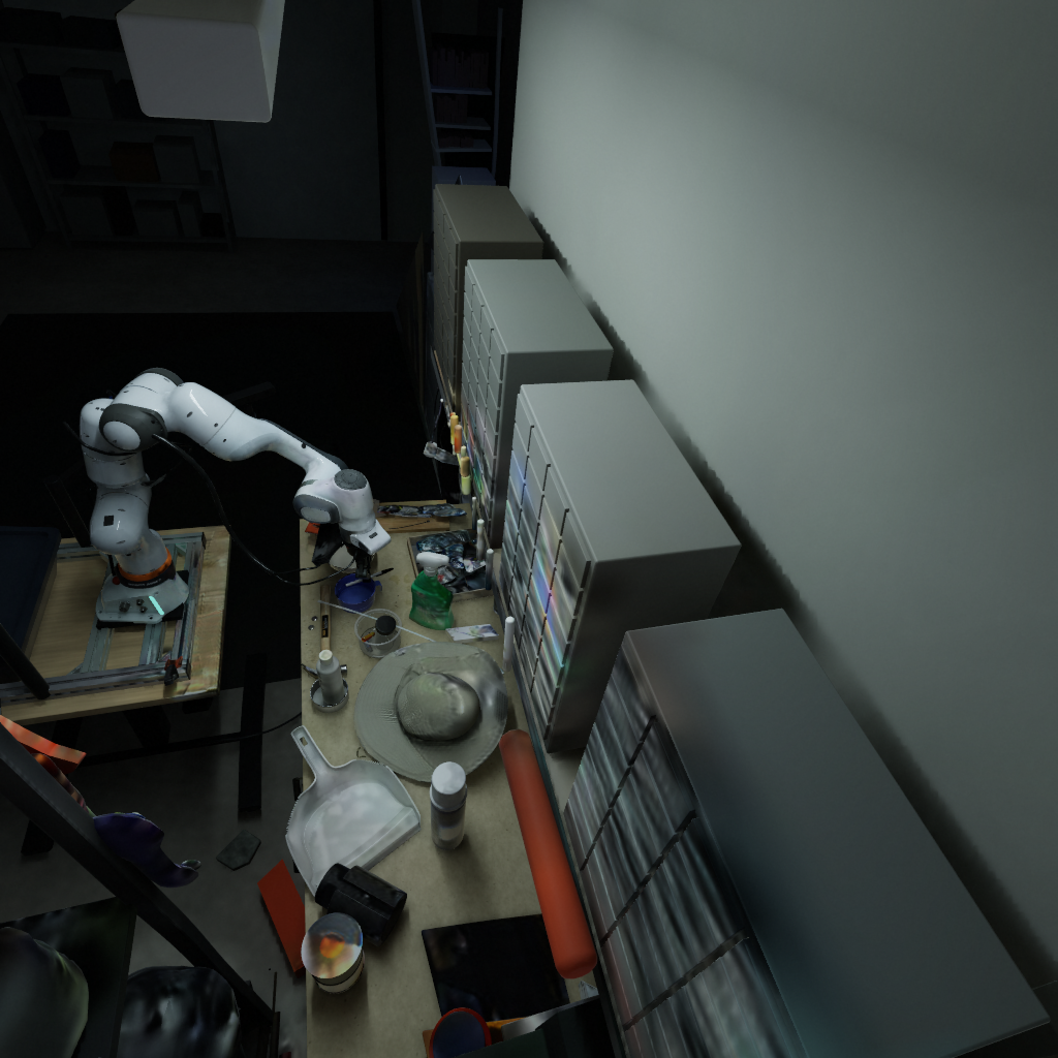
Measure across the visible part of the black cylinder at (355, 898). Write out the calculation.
Actual size ≈ 16.0 cm
Opposite edges: (322, 879), (396, 922)
Size in pixels = √((396 − 322)² + (922 − 879)²) = 86 px
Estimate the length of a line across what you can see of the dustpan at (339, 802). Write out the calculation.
Actual size ≈ 33.4 cm
Opposite edges: (301, 726), (372, 867)
Size in pixels = √((372 − 301)² + (867 − 726)²) = 158 px
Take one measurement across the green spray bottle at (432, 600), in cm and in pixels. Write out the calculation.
Actual size ≈ 10.9 cm
Opposite edges: (412, 599), (452, 601)
Size in pixels = √((452 − 412)² + (601 − 599)²) = 40 px
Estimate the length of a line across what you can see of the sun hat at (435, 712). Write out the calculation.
Actual size ≈ 36.5 cm
Opposite edges: (354, 712), (508, 712)
Size in pixels = 508 − 354 = 154 px
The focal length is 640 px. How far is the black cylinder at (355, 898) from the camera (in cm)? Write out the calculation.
Depth = focal length × actual size ÷ size in pixels = 640 × 16.0 ÷ 86 = 119.1 cm
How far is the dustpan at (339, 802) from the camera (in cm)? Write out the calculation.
Depth = focal length × actual size ÷ size in pixels = 640 × 33.4 ÷ 158 = 135.3 cm
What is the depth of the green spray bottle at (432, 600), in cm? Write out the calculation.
Depth = focal length × actual size ÷ size in pixels = 640 × 10.9 ÷ 40 = 174.4 cm
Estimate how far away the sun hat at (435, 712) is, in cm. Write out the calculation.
Depth = focal length × actual size ÷ size in pixels = 640 × 36.5 ÷ 154 = 151.7 cm
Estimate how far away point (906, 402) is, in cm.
54.5
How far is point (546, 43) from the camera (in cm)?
126.4
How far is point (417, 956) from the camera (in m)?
1.175
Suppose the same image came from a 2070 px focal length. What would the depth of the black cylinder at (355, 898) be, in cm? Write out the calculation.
Depth = focal length × actual size ÷ size in pixels = 2070 × 16.0 ÷ 86 = 385.1 cm
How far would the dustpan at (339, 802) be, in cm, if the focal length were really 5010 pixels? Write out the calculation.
Depth = focal length × actual size ÷ size in pixels = 5010 × 33.4 ÷ 158 = 1059.1 cm
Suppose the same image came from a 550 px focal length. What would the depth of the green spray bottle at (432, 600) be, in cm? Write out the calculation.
Depth = focal length × actual size ÷ size in pixels = 550 × 10.9 ÷ 40 = 149.9 cm
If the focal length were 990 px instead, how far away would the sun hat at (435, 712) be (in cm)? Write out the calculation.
Depth = focal length × actual size ÷ size in pixels = 990 × 36.5 ÷ 154 = 234.6 cm
